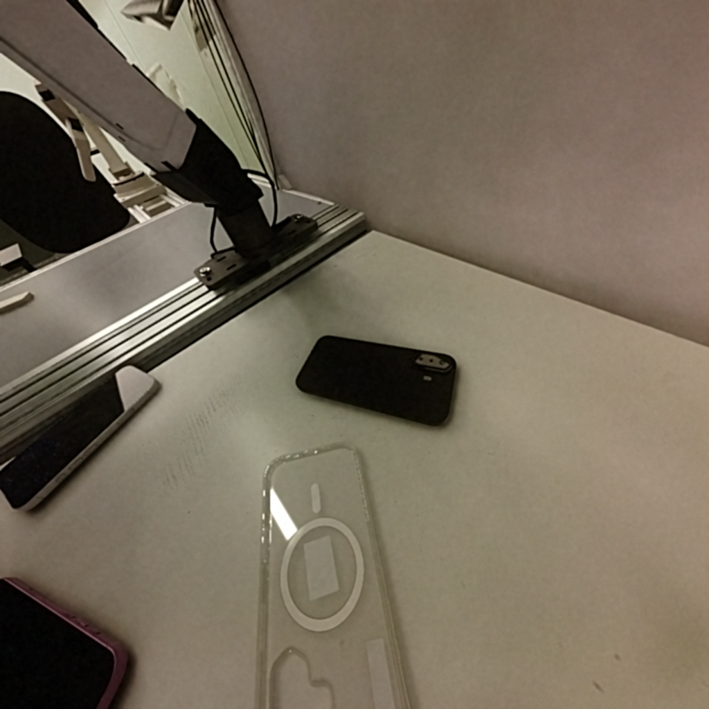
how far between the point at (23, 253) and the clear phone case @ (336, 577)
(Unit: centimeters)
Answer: 172.0
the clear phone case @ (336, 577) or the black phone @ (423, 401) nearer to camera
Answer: clear phone case
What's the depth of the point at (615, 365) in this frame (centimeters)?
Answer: 20.7
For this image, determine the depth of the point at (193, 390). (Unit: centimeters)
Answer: 28.0
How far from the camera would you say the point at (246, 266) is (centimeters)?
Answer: 36.4
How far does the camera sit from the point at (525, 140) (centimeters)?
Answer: 21.8
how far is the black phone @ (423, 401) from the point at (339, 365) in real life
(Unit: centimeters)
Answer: 8.8
